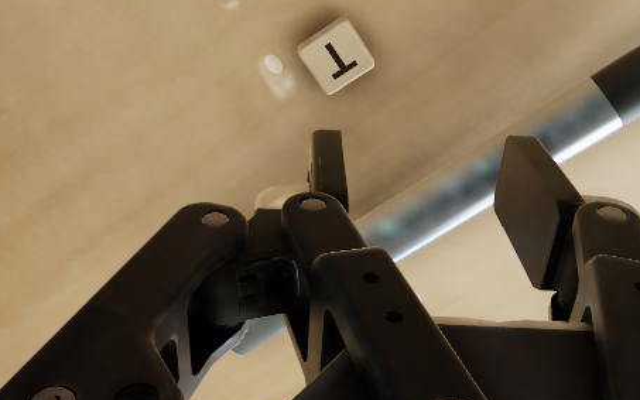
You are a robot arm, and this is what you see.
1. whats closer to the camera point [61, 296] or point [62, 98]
point [62, 98]
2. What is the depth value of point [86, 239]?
~24.9cm
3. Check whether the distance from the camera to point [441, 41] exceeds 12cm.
yes
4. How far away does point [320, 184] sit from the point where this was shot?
~13.7cm
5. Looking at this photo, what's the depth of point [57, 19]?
~20.7cm
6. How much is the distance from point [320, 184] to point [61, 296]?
~17.1cm
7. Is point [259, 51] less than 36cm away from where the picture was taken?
yes
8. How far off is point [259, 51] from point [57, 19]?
~6.7cm
